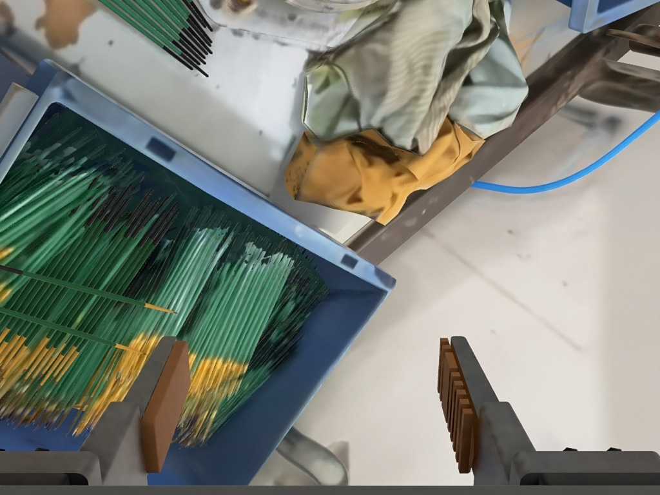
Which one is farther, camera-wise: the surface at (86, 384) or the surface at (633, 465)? the surface at (86, 384)
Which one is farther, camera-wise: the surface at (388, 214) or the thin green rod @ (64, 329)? the surface at (388, 214)
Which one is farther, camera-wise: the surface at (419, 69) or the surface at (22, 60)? the surface at (419, 69)
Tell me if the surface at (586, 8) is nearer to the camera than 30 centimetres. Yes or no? no
